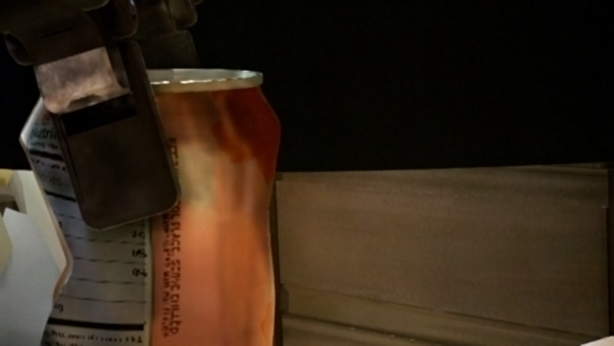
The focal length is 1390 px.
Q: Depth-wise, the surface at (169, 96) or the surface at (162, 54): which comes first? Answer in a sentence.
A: Measured from the camera, the closer of the surface at (169, 96) and the surface at (162, 54) is the surface at (169, 96).
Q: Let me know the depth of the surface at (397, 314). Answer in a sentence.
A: The range from the camera to the surface at (397, 314) is 202.2 cm.
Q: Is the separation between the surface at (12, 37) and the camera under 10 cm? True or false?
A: False.
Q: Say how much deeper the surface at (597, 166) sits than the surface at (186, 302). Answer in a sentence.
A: The distance from the camera to the surface at (597, 166) exceeds that to the surface at (186, 302) by 139.6 cm.
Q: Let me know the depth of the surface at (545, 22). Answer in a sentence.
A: The camera's distance to the surface at (545, 22) comes out to 41.6 cm.
